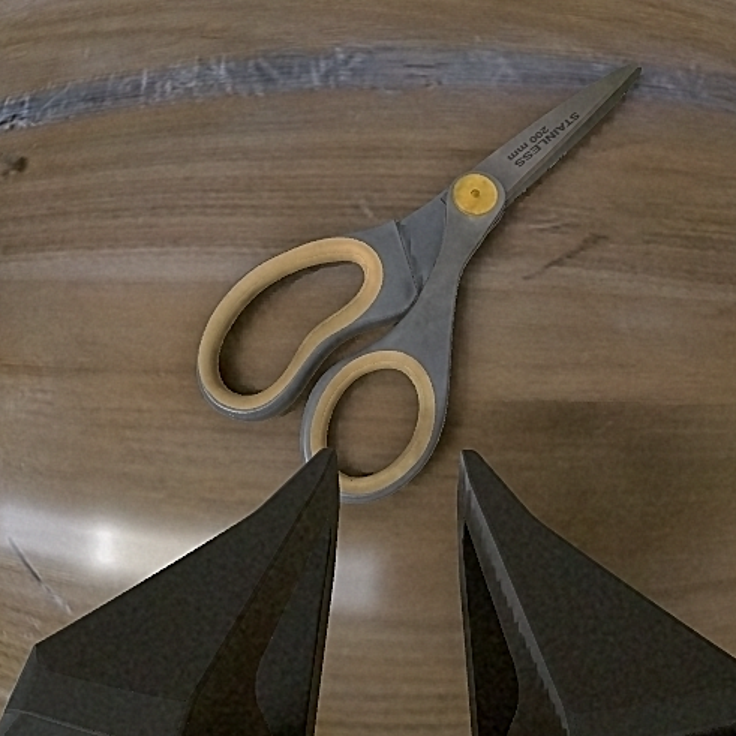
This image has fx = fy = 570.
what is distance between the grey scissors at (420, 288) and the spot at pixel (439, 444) They're about 2.0 inches apart.
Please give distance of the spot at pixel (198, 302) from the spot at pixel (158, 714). It's about 6.6 inches.
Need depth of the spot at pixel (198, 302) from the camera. The camera is 7.7 inches from the spot at pixel (198, 302).
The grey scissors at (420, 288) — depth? About 7.2 inches from the camera.
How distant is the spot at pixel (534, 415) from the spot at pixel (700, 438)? Around 2.4 inches, point to point.
